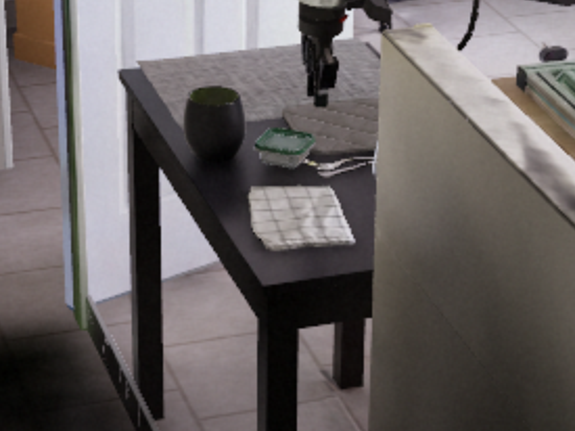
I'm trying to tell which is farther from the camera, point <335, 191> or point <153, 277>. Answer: point <153, 277>
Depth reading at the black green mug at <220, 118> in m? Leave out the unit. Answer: 3.31
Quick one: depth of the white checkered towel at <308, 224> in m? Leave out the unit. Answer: 3.14
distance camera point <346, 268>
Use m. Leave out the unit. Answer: 3.03
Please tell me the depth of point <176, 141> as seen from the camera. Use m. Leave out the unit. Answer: 3.45
